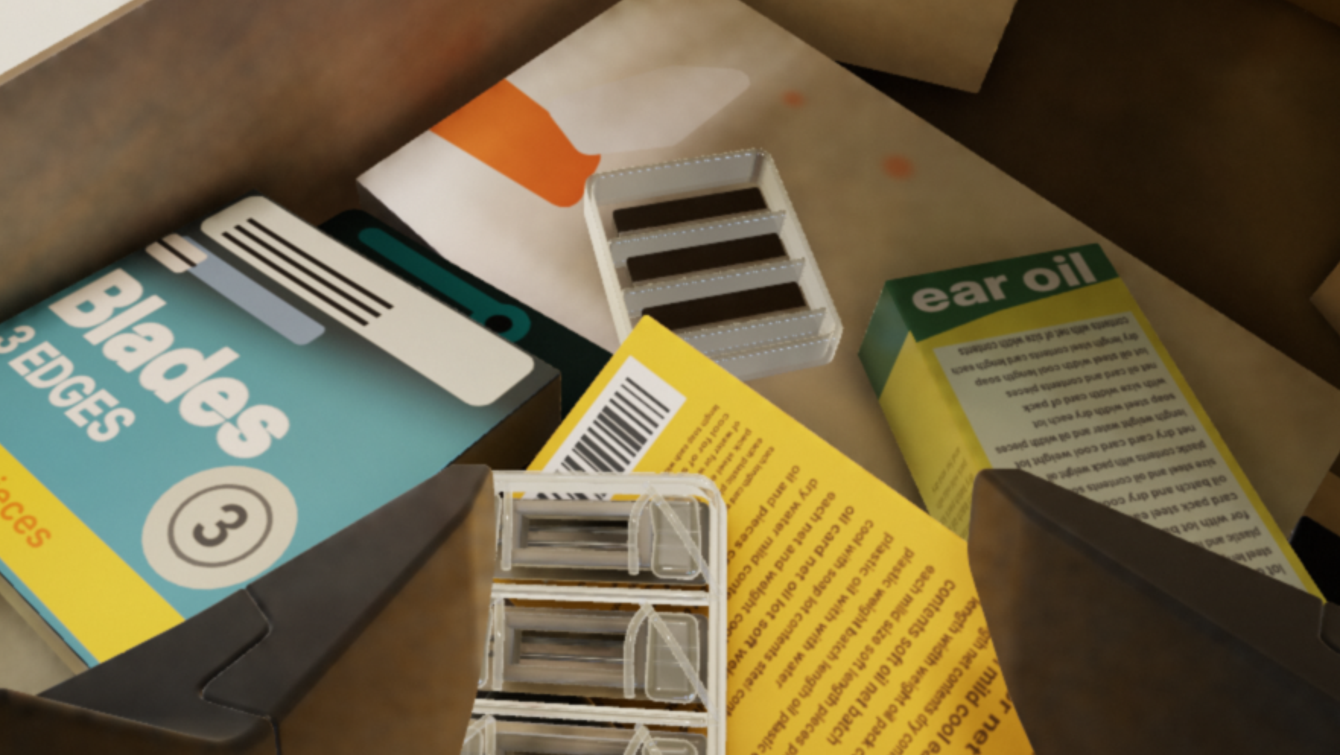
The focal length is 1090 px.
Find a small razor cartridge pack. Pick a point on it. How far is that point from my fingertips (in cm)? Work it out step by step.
Where the fingertips would meet: at (729, 518), depth ≈ 10.9 cm
Small razor cartridge pack: at (712, 305), depth ≈ 22.1 cm
Ahead = object depth - fingertip depth = 22.1 - 10.9 = 11.2 cm
Right of the fingertips ≈ 1.1 cm
Down from the fingertips ≈ -1.8 cm
Total distance = √(ahead² + right² + down²) = √(11.2² + 1.1² + (-1.8)²) = 11.4 cm
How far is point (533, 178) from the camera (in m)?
0.247
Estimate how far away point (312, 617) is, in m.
0.070
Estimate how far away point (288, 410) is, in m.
0.177
